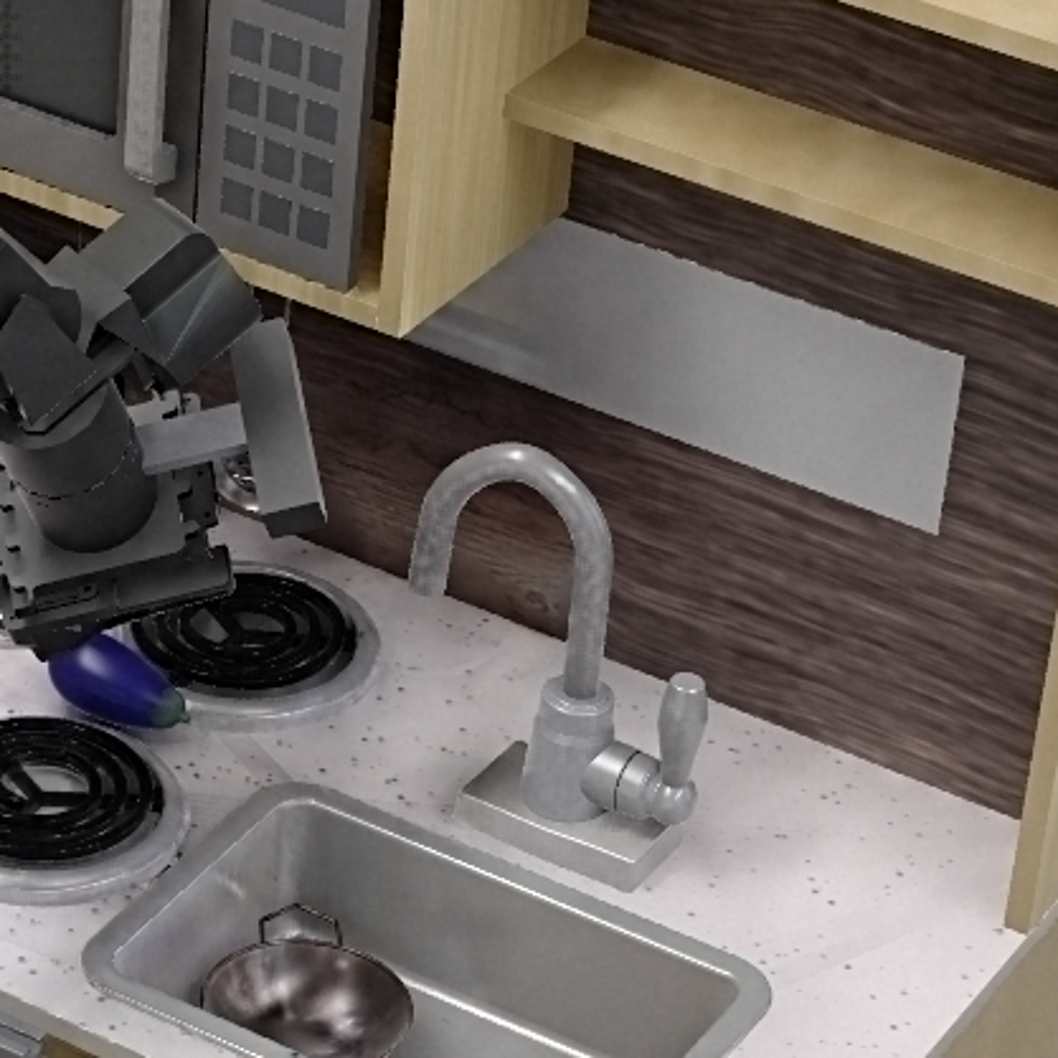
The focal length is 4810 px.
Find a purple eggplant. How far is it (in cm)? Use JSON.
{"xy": [123, 698], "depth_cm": 219.7}
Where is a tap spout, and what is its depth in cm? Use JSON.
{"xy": [478, 470], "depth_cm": 209.6}
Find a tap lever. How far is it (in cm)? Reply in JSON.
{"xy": [681, 734], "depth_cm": 210.4}
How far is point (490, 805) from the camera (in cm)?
215.8
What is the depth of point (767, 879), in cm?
215.0
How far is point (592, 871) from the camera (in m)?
2.140
